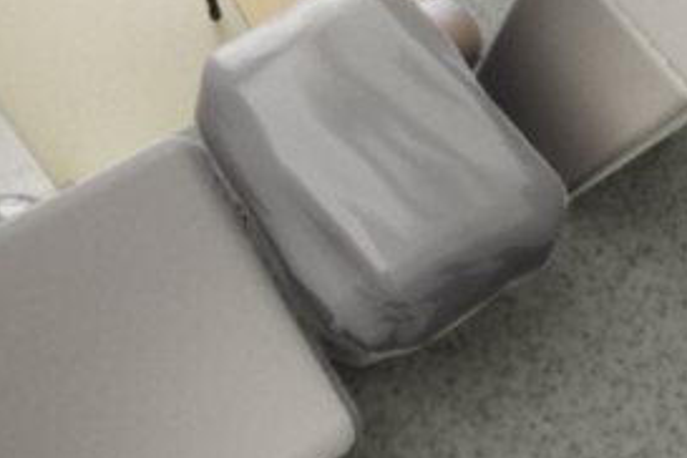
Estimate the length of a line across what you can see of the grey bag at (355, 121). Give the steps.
Real span ~ 19.0 cm
Opposite edges: (287, 7), (471, 314)
Span in the image = sqrt((471 - 287)**2 + (314 - 7)**2) = 358 px
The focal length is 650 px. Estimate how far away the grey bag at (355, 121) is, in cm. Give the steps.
Distance from the camera = focal length * real span / span in the image = 650 * 19.0 / 358 = 34.5 cm
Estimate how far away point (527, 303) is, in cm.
45.5
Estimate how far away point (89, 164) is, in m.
1.45
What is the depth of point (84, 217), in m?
0.34
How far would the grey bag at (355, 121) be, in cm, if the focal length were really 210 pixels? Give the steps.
Distance from the camera = focal length * real span / span in the image = 210 * 19.0 / 358 = 11.1 cm
